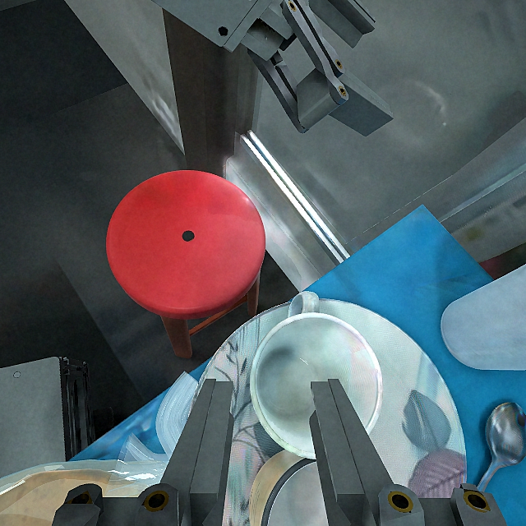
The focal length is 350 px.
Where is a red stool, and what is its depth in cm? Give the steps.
Location: (159, 223)
Edges: (145, 180), (230, 311)
Span in pixels = √((230 - 145)² + (311 - 180)²) = 156 px
True span ≈ 28.8 cm
Depth = focal length × true span / span in pixels = 350 × 28.8 / 156 = 64.6 cm
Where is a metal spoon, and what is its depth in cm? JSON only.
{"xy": [506, 445], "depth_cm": 31.3}
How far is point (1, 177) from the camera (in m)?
1.077
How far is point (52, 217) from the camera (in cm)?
105.4
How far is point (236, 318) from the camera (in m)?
1.021
